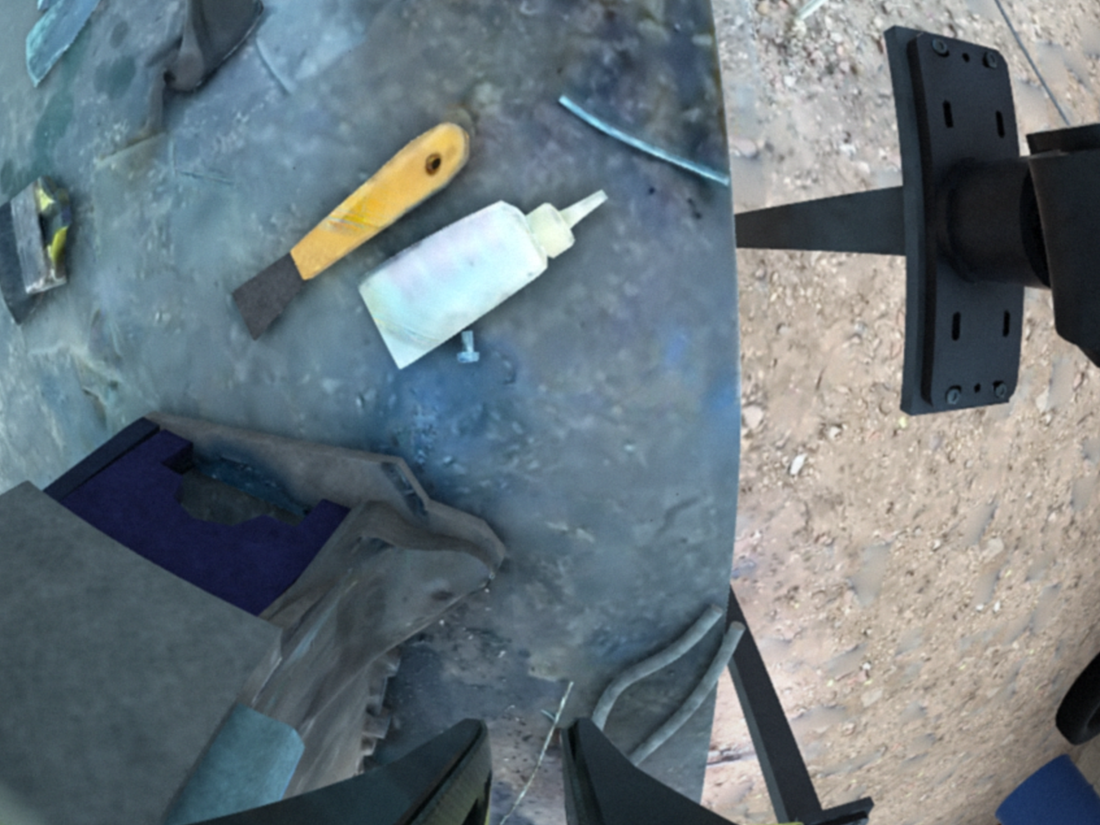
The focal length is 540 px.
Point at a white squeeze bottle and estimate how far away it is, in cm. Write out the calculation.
Position in the image: (488, 268)
Endpoints: (427, 236), (478, 318)
Span in the image = sqrt((478 - 427)**2 + (318 - 236)**2) = 97 px
Physical span ~ 4.4 cm
Distance = focal length * physical span / span in the image = 540 * 4.4 / 97 = 24.5 cm
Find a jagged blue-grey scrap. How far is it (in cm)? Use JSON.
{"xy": [46, 55], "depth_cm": 20.5}
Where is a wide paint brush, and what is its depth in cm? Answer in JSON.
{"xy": [27, 274], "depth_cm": 22.7}
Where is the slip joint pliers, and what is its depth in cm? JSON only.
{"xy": [599, 717], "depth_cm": 30.0}
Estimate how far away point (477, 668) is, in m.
0.302
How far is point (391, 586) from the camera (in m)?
0.239
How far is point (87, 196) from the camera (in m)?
0.235
